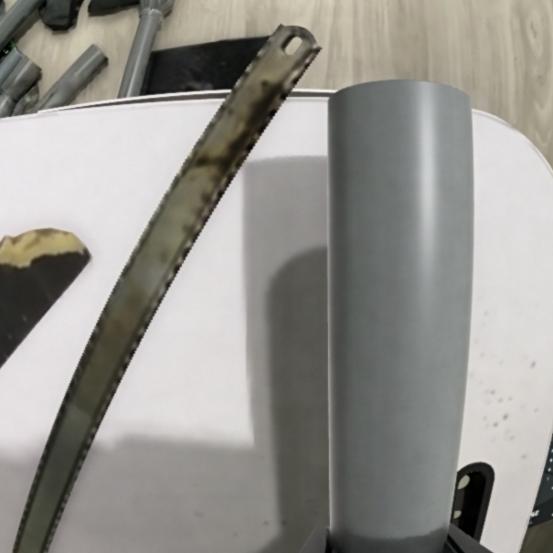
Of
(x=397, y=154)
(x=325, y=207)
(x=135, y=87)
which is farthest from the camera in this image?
(x=135, y=87)

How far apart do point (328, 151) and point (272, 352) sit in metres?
0.087

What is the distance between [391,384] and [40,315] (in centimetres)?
13.8

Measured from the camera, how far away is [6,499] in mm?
168

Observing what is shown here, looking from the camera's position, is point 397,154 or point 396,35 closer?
point 397,154

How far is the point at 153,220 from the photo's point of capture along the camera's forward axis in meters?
0.148

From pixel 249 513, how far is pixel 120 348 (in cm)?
8.8

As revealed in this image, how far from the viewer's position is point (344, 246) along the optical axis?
3.33 inches

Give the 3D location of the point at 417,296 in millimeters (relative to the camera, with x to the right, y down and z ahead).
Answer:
(27, 4, 78)

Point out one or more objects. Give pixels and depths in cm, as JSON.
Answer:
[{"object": "long grey pvc pipe", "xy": [396, 240], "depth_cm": 7.7}, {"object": "hacksaw blade", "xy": [63, 470], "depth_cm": 16.3}]

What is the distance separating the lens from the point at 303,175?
147 mm

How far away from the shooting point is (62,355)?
157 mm

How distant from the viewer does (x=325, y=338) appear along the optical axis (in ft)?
0.509

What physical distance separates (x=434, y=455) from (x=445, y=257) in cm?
4.4

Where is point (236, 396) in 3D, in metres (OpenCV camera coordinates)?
(-0.016, 0.046, 0.158)

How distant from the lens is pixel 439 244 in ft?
0.251

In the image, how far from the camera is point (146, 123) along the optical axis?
5.72 inches

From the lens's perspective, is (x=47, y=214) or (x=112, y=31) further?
(x=112, y=31)
